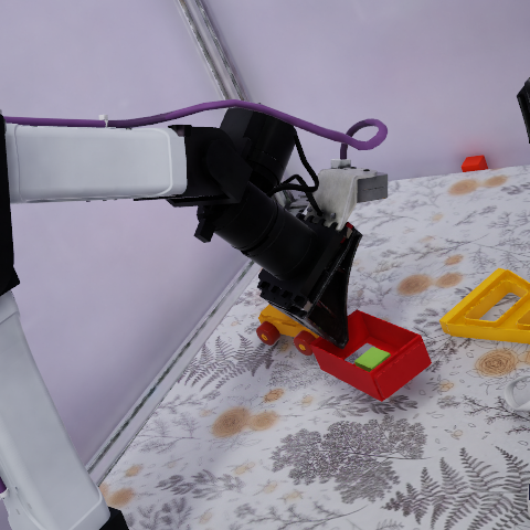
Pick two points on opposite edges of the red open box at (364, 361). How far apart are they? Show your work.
Physical size ≈ 7.2 cm
Edges: (352, 386), (387, 321)
Apparent size = √((387 - 352)² + (386 - 321)²) = 74 px
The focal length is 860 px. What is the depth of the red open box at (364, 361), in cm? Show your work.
Depth = focal length × physical size / apparent size = 860 × 7.2 / 74 = 83.7 cm
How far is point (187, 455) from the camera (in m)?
0.919
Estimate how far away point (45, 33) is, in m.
1.052
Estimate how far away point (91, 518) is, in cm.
62.4
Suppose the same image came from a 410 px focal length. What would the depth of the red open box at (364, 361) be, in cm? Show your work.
Depth = focal length × physical size / apparent size = 410 × 7.2 / 74 = 39.9 cm
